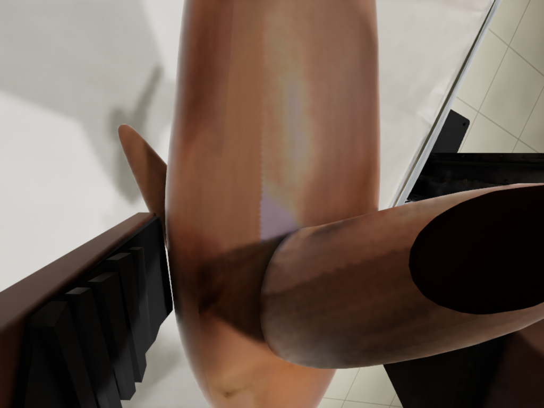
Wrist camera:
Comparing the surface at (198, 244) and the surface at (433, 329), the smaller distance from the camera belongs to the surface at (433, 329).
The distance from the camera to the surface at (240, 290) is 1.7 inches.
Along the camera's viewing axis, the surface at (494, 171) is 22.2 inches out.
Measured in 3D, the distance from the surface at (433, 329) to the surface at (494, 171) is 28.9 inches.
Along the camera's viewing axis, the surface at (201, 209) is 1.7 inches out.
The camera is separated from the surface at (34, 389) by 1.1 inches.
